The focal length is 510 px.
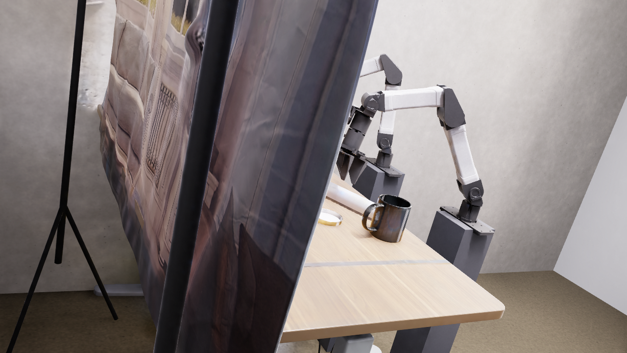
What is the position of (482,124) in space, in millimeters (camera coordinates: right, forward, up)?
(987, 2986, 301)

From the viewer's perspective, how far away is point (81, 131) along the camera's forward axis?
2040 millimetres

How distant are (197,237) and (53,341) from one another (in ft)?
4.912

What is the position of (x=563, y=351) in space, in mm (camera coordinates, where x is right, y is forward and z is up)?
(1352, 2773, -949)

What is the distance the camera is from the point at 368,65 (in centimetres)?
199.4

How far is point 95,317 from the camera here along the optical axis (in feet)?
7.033

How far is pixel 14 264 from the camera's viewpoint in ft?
6.957

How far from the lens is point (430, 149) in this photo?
2.882m

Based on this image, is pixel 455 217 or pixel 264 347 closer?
pixel 264 347

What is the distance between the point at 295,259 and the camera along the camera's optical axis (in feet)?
1.898

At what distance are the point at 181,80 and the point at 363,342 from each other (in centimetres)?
62.9

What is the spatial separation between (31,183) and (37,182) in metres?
0.021

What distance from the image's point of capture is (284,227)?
1.935 ft

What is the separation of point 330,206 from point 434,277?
1.359 feet

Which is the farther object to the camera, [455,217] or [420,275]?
[455,217]

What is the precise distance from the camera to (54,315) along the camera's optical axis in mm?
2097
